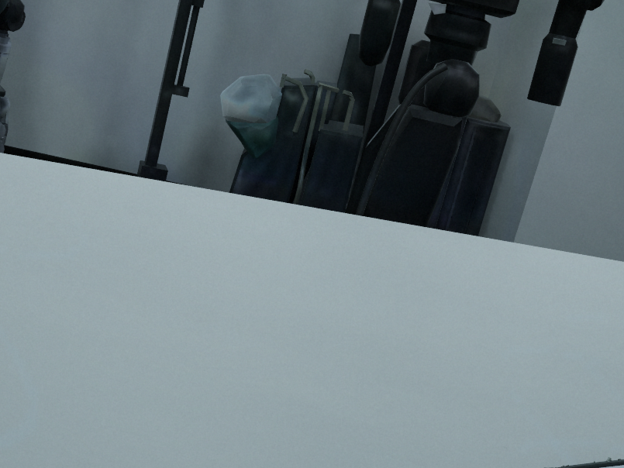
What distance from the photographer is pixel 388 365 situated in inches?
16.47

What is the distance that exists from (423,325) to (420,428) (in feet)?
0.449

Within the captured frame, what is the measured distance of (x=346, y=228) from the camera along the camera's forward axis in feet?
2.223

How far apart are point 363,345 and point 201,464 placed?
160mm

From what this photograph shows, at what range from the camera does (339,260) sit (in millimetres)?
580

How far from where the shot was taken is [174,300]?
430mm

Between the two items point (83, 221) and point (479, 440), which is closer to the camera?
point (479, 440)

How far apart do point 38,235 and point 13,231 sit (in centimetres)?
1.3

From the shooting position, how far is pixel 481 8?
1.959 metres

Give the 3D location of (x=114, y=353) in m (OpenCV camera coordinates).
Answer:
(-0.077, 0.047, 0.353)

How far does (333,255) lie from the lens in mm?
590

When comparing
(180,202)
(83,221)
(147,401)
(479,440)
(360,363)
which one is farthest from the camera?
(180,202)

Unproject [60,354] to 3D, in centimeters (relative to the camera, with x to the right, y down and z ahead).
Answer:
(-9.4, 4.5, 33.9)

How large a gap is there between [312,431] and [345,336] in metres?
0.114

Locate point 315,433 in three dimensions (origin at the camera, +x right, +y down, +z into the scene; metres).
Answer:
(0.001, 0.072, 0.330)

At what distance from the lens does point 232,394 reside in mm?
345

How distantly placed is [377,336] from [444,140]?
61.18 inches

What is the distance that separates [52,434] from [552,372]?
0.276m

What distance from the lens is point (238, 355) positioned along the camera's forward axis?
38.4 centimetres

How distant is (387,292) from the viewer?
0.536m

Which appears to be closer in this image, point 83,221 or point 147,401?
point 147,401

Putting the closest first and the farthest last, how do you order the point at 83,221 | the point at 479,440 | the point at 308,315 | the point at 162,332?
the point at 479,440, the point at 162,332, the point at 308,315, the point at 83,221

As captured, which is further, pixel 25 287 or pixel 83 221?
pixel 83 221
